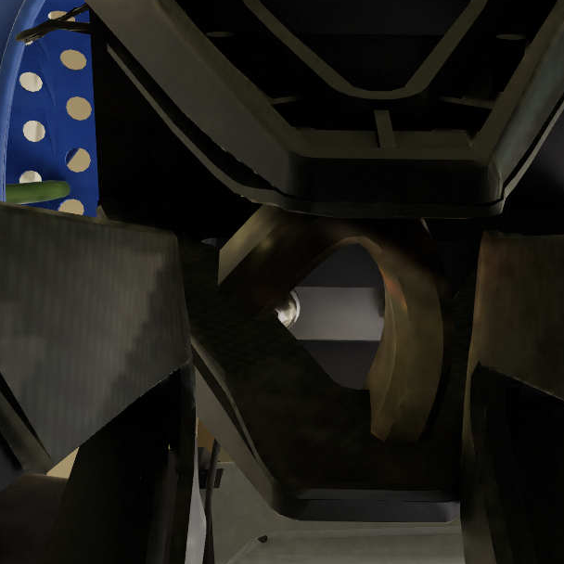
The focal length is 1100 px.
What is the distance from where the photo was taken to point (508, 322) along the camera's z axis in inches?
2.67

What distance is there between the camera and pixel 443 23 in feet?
0.406

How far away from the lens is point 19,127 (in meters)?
0.508

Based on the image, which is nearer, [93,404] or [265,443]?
[93,404]

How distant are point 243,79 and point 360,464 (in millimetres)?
30

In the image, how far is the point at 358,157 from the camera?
7.2 centimetres

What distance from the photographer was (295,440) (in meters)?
0.085

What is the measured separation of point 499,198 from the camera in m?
0.074

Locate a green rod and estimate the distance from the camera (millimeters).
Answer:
(43, 194), 485 millimeters

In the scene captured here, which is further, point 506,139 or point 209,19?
point 209,19

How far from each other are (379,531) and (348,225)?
407 mm

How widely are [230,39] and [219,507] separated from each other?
43.5 cm

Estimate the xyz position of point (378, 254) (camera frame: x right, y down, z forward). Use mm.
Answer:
(7, -2, 79)

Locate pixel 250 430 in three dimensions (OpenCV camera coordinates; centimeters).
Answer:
(-0.2, 1.2, 8.6)

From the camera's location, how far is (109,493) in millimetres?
72

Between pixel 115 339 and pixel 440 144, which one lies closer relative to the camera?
pixel 115 339

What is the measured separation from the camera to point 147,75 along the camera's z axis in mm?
113

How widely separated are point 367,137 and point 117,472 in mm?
29
